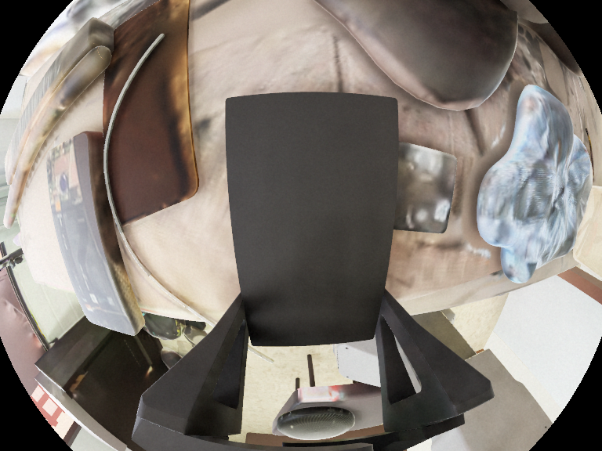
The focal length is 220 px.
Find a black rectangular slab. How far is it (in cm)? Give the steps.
Pixel: (285, 247)
Endpoints: (230, 221), (394, 216)
Apparent size = sqrt((394 - 230)^2 + (221 - 216)^2) = 164 px
Actual size ≈ 7.1 cm
Depth = focal length * actual size / apparent size = 220 * 7.1 / 164 = 9.5 cm
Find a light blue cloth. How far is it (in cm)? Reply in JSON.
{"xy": [513, 193], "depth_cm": 9.2}
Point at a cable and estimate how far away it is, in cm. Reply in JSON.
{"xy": [157, 283], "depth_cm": 12.6}
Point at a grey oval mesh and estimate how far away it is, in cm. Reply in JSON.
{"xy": [316, 427], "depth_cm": 63.4}
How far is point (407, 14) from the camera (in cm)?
6.3
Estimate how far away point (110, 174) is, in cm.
10.6
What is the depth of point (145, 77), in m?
0.090
